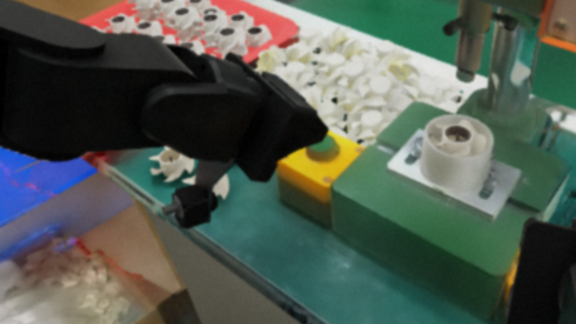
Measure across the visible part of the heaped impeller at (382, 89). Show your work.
Real size ≈ 4.6 cm
Edges: (358, 89), (400, 89)
Size in pixels = 400 - 358 = 42 px
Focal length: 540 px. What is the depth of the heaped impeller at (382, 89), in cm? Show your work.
Depth = focal length × real size / size in pixels = 540 × 4.6 / 42 = 59.1 cm
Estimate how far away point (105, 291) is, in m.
1.06
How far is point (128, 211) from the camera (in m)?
1.23
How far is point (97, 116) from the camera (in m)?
0.32
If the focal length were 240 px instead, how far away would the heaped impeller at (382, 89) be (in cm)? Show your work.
Depth = focal length × real size / size in pixels = 240 × 4.6 / 42 = 26.3 cm
